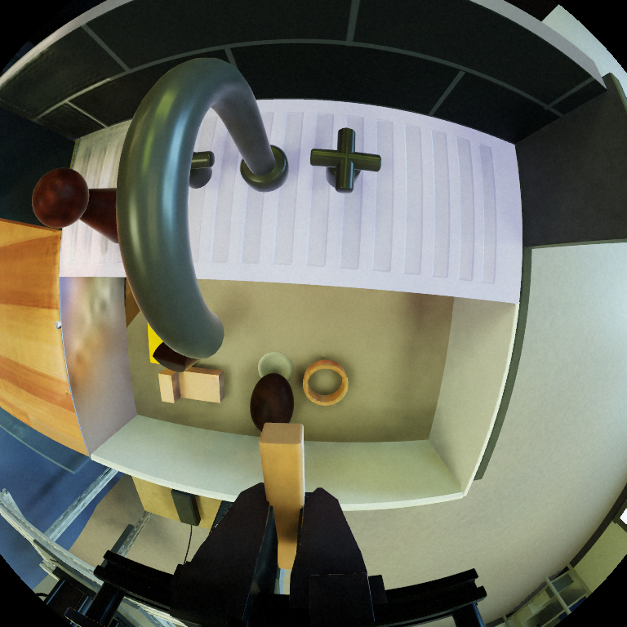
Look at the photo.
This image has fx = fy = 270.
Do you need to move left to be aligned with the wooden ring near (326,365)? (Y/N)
N

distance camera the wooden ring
Roughly 0.232 metres from the viewpoint.

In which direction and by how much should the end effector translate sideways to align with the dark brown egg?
Best guess: 0.029 metres left.

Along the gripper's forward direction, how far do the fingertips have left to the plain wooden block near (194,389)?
0.156 metres forward.

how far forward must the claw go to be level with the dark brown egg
Estimated 0.135 metres.

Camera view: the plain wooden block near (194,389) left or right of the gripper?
From what I can see, left.

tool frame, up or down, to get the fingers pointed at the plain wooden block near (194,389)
You'd move down.

